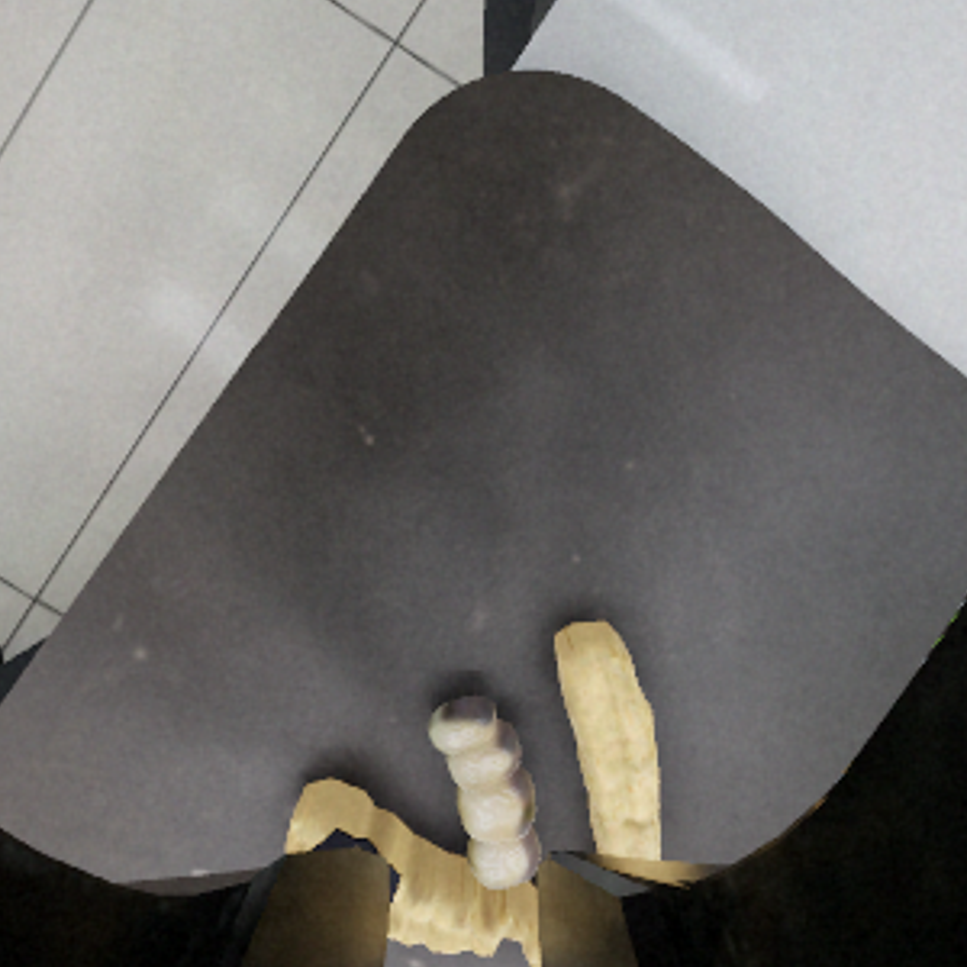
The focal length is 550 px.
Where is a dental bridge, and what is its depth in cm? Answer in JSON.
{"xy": [485, 775], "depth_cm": 9.7}
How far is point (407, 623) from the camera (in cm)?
10.3
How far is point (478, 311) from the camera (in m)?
0.098
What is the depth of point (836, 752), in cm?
10.5
